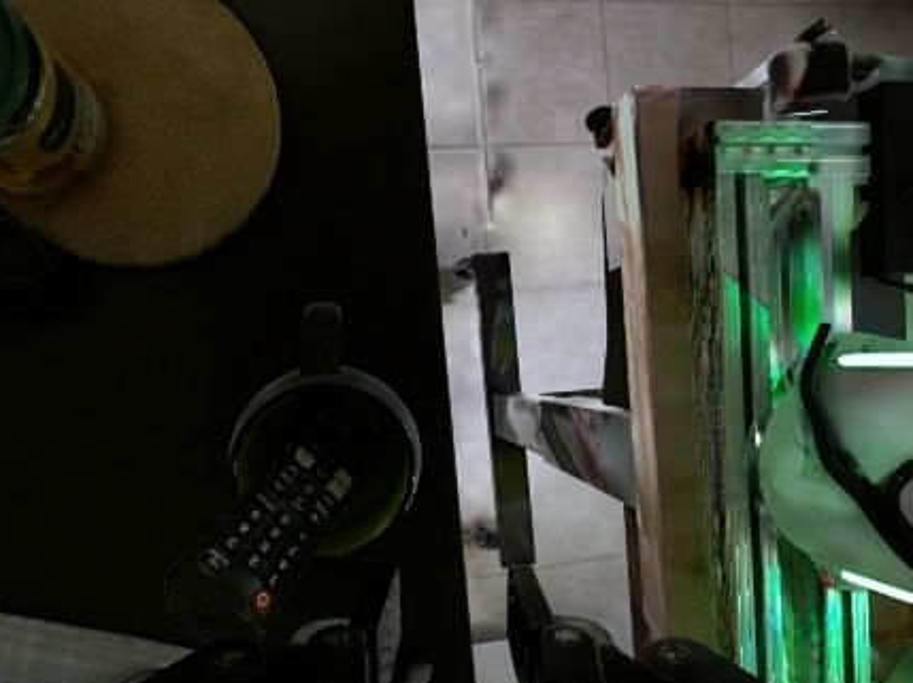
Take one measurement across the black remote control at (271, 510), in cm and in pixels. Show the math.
Real size ≈ 4.2 cm
Edge pixels: (247, 487), (314, 550)
Size in the image = sqrt((314 - 247)^2 + (550 - 487)^2) = 92 px
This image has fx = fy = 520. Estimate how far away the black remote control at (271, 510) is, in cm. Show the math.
Distance = focal length * real size / size in the image = 520 * 4.2 / 92 = 23.7 cm
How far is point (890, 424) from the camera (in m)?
0.297
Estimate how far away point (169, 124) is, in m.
0.321
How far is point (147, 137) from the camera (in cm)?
31.9
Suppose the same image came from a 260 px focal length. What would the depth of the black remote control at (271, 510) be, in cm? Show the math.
Distance = focal length * real size / size in the image = 260 * 4.2 / 92 = 11.9 cm
